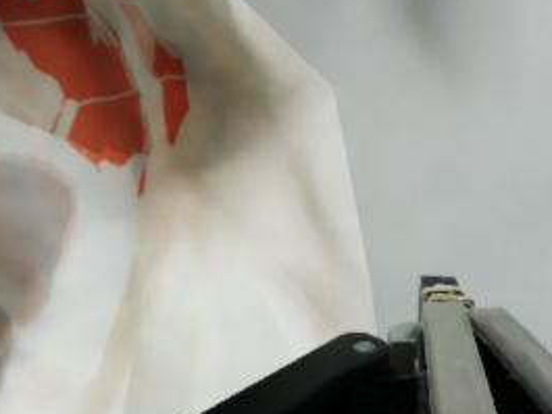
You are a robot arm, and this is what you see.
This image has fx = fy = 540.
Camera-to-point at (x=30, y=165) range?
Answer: approx. 26.5 centimeters
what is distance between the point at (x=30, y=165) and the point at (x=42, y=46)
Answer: approx. 5.3 centimeters
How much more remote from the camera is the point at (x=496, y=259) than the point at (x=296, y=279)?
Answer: approx. 7.1 centimeters
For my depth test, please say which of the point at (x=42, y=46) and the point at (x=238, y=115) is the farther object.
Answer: the point at (x=42, y=46)
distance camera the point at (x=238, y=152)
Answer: approx. 19.8 centimeters
